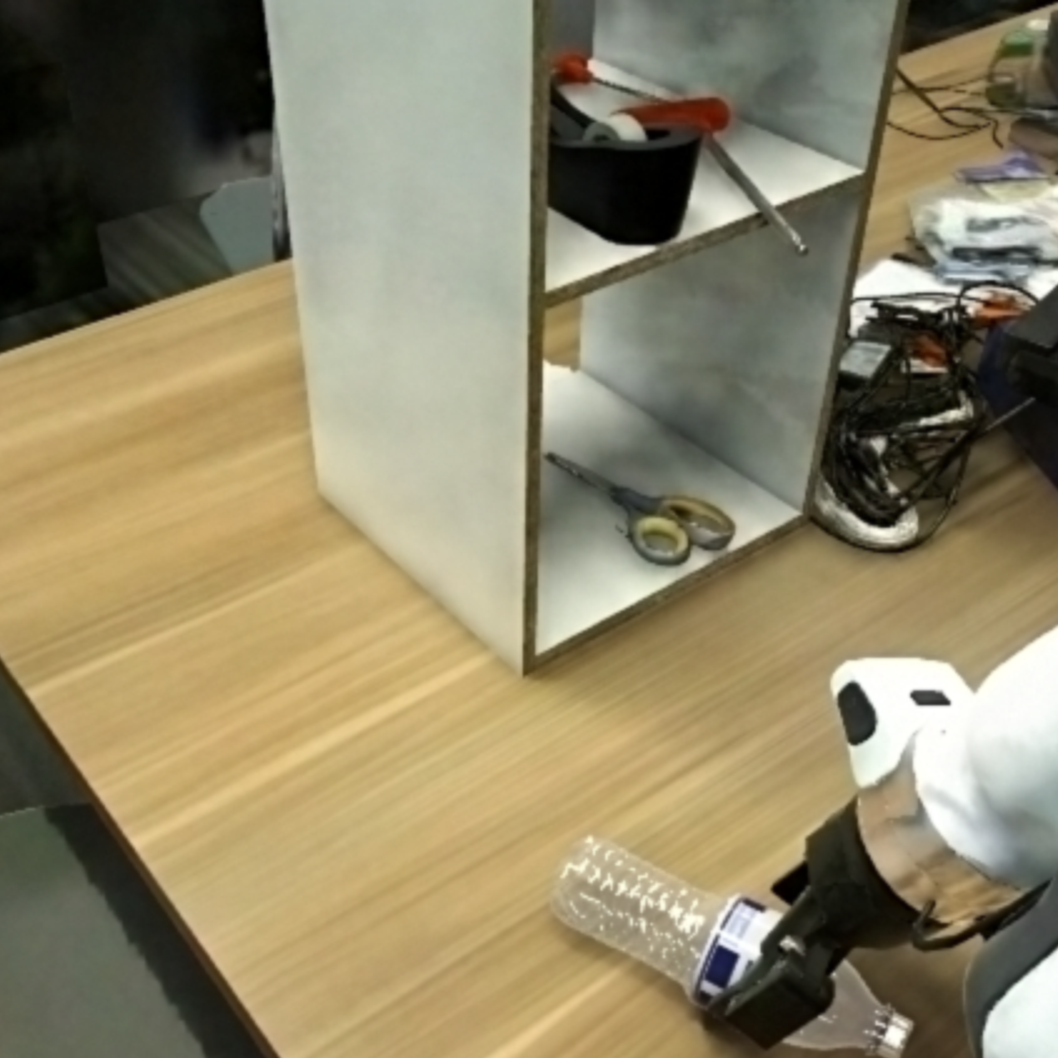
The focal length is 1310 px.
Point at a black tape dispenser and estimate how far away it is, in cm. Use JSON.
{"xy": [604, 186], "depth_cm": 80.9}
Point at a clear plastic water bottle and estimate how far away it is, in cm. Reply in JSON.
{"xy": [586, 889], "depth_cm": 76.9}
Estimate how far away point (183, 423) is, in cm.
124.1
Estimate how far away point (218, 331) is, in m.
1.373
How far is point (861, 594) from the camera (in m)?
1.053
